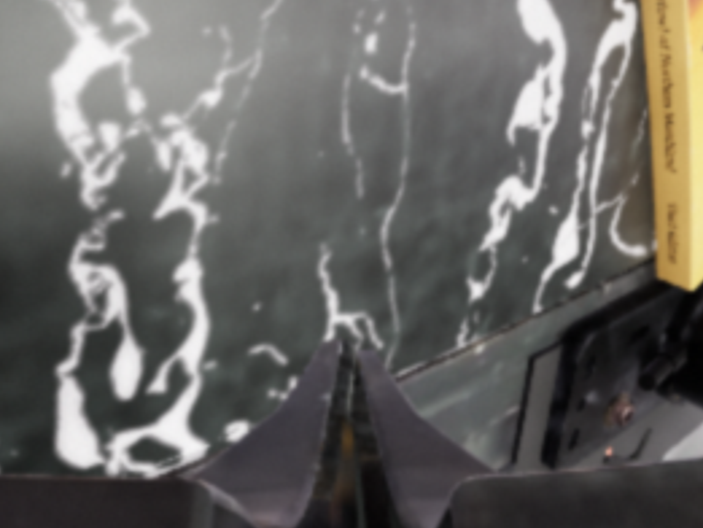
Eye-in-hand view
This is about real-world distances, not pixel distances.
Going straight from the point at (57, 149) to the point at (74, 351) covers 1.8in.
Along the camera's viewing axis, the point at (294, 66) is 7.5in out.
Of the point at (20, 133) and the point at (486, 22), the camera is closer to the point at (20, 133).
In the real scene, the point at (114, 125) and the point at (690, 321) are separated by 10.9in, point to point.
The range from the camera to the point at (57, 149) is 6.4in.
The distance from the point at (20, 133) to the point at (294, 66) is 2.6in.
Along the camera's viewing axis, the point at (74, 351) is 7.2in out.
